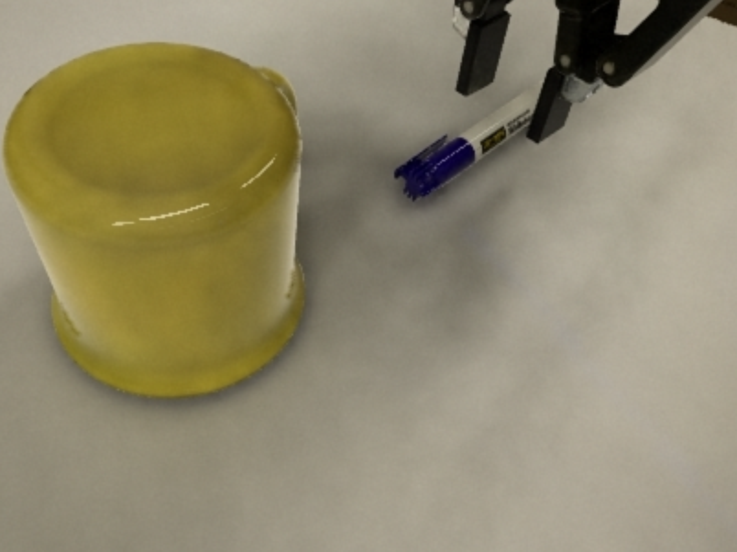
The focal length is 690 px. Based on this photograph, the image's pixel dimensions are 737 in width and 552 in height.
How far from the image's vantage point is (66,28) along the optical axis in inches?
14.81

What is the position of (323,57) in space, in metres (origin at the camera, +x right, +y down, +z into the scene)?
(-0.025, -0.121, 0.385)

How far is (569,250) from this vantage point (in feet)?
1.030

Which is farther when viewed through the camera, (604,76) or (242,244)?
(604,76)

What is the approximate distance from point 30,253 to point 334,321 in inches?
4.98

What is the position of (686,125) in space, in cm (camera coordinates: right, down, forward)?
(17.4, -8.2, 38.3)

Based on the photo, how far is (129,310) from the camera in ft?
0.690

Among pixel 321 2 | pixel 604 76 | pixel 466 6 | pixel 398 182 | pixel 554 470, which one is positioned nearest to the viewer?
pixel 554 470

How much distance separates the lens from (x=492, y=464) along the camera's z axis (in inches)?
9.63

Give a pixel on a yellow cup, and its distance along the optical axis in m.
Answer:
[129, 195], 0.187 m

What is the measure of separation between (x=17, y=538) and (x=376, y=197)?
0.643ft

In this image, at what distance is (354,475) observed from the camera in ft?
0.775

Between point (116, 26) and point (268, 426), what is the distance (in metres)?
0.257

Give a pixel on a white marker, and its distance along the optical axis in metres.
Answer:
[492, 127], 0.339 metres

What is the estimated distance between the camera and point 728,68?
0.424m

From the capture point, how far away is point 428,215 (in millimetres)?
318

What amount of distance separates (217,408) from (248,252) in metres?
0.069

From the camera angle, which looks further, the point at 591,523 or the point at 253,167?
the point at 591,523

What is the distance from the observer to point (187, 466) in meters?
0.232
